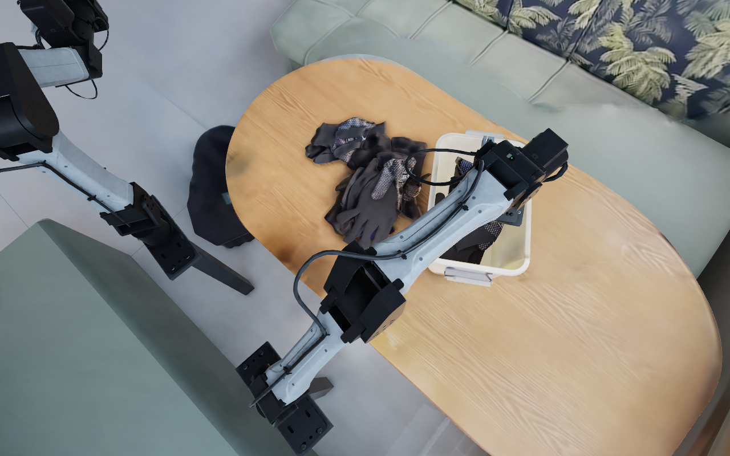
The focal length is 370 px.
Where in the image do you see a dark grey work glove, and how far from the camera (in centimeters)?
(385,215), 79.4 centimeters

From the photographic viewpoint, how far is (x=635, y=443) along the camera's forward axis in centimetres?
67.1

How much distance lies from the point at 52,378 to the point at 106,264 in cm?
34.6

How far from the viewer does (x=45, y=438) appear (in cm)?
86.9

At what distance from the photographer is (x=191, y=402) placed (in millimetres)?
884

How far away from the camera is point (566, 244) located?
31.81 inches

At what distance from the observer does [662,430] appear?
0.676m

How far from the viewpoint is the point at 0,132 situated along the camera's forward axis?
49.1cm

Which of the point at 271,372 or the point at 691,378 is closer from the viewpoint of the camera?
the point at 271,372

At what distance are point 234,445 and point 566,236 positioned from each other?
88.6 centimetres

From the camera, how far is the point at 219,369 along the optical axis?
1138 mm

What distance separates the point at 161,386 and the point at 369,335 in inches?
28.32

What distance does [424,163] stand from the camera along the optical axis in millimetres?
895

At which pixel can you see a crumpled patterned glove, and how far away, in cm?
[347, 142], 89.7 cm

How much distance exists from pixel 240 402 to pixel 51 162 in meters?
0.771

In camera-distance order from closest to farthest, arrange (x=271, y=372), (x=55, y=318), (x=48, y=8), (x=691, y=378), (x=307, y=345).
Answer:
(x=307, y=345) → (x=271, y=372) → (x=48, y=8) → (x=691, y=378) → (x=55, y=318)

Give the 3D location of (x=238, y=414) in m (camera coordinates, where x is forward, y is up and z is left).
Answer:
(0.960, -0.483, 0.327)

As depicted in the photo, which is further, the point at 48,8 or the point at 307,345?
the point at 48,8

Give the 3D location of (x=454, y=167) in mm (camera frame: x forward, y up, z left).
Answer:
(832, 135, -200)
